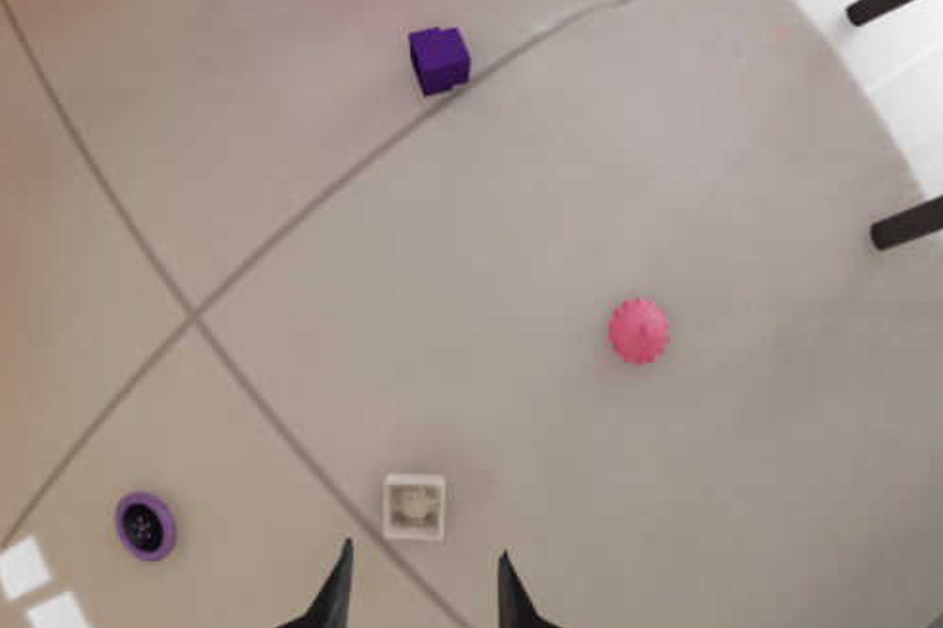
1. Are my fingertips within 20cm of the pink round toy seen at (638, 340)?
yes
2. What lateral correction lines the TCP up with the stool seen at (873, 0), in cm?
26.8cm to the right
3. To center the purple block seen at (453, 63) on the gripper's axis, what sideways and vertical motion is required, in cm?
1.0cm to the right / 13.7cm up
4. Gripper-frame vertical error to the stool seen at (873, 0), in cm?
23.3cm up
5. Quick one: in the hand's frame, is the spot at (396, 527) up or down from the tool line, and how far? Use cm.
2.9cm down
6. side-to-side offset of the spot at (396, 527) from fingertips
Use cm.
1.2cm to the left
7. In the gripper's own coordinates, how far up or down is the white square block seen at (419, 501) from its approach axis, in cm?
1.9cm down
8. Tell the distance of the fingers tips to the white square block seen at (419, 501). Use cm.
about 5.0cm
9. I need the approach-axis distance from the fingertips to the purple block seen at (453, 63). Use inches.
about 4.2in
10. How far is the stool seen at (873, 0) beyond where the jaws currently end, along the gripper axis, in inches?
about 5.7in
